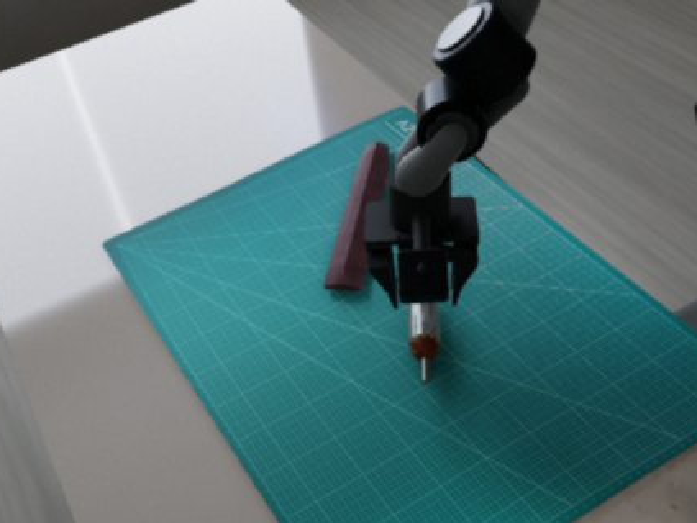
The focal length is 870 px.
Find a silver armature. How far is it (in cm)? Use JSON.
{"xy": [428, 318], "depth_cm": 87.1}
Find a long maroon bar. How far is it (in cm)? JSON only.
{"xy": [346, 254], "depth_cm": 96.7}
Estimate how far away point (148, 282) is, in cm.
100.4
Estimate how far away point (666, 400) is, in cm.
80.5
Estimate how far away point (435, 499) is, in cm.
76.5
